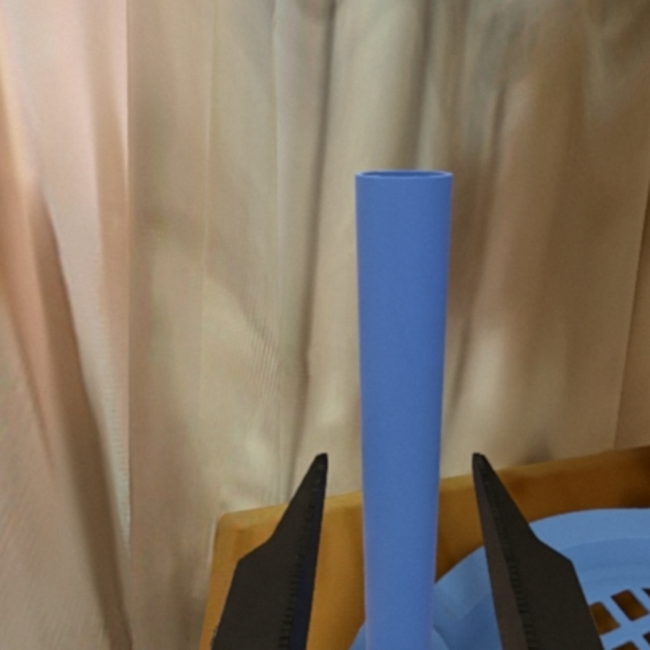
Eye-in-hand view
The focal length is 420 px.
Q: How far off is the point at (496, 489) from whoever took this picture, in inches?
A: 4.1 inches
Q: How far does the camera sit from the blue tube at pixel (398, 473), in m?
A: 0.105 meters
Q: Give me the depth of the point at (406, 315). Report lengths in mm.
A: 88 millimeters
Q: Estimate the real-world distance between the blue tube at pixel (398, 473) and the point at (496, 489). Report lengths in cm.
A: 2.5 centimeters
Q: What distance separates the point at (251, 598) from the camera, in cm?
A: 9.0 centimeters
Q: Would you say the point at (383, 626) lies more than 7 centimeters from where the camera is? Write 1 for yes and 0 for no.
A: 1
